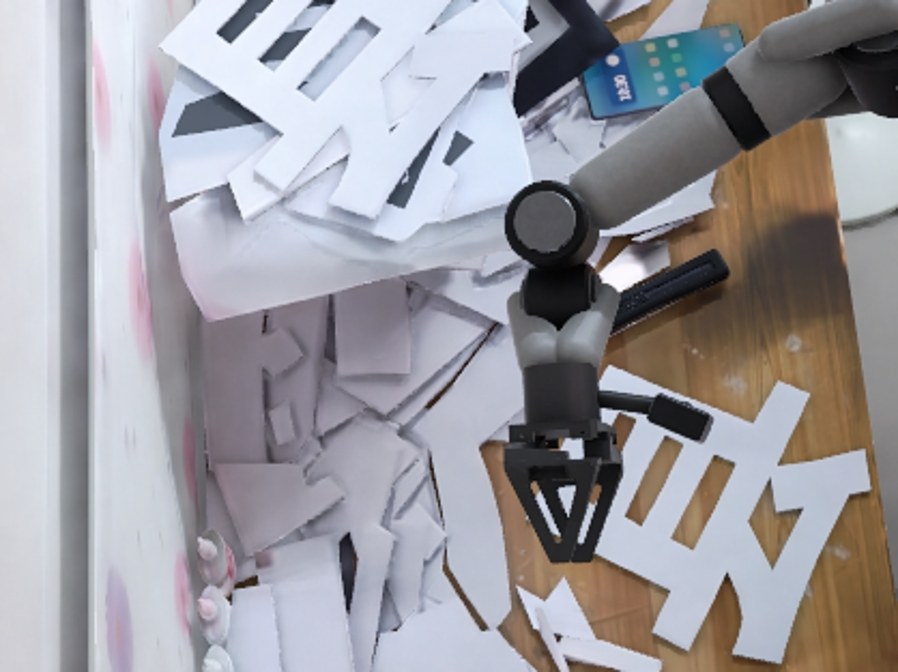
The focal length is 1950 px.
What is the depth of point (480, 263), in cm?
167.9
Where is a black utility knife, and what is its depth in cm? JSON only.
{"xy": [662, 290], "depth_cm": 181.2}
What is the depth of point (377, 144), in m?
1.641
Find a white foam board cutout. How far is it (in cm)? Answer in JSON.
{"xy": [222, 65], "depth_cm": 168.8}
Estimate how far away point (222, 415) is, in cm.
181.2
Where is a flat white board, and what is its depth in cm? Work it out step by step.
Position in the image: (263, 653)
Endpoints: (230, 627), (277, 627)
Span in pixels = 277 − 230 = 47 px
Actual span ≈ 4.2 cm
Depth = focal length × actual span ÷ span in pixels = 1950 × 4.2 ÷ 47 = 174.3 cm
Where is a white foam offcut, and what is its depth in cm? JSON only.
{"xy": [473, 548], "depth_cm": 175.2}
